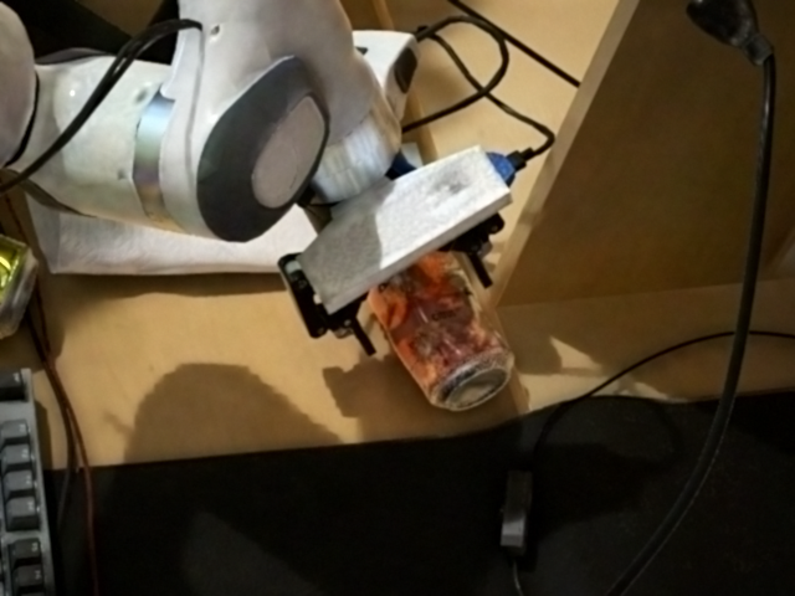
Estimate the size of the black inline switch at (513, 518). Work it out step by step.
Physical span ≈ 5.8 cm
Edges: (510, 555), (519, 470)
Span in the image = √((519 − 510)² + (555 − 470)²) = 85 px
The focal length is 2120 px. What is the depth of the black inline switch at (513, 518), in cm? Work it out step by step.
Depth = focal length × physical span ÷ span in the image = 2120 × 5.8 ÷ 85 = 144.7 cm
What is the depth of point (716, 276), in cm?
156.3
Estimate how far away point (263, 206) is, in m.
1.21
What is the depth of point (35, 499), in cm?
133.2
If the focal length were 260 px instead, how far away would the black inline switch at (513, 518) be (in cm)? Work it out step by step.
Depth = focal length × physical span ÷ span in the image = 260 × 5.8 ÷ 85 = 17.7 cm
